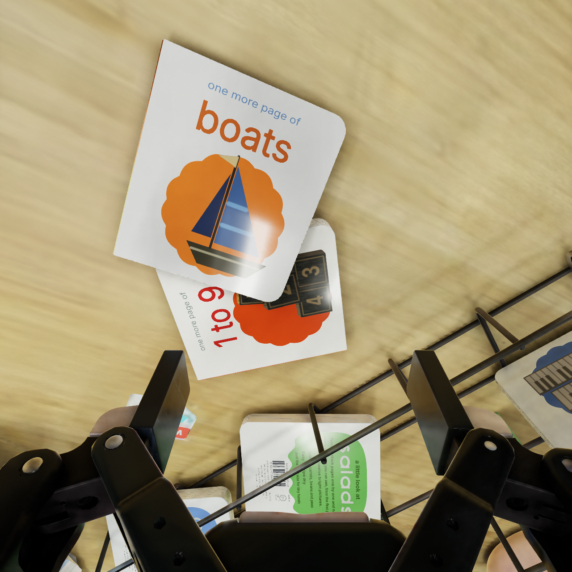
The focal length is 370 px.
- I need to know which of the white book at (223, 171) and the black rack at (392, 416) is farther from the camera.
- The black rack
- Measure the straight-line distance from the white book at (223, 171) to the black rack at (392, 416).
- About 16.7 centimeters
- Tell me the distance from the viewpoint to pixel (115, 468).
- About 9.2 centimeters
- how much farther is pixel (311, 318) compared to pixel (158, 523)
- About 15.0 centimeters
- Judging from the image, how far is pixel (300, 566) from pixel (255, 541)?
- About 1.1 centimeters
- Please tell me the depth of pixel (377, 261) as seen from the camera.
- About 22.9 centimeters
- What is the depth value of pixel (255, 541)?
- About 8.0 centimeters
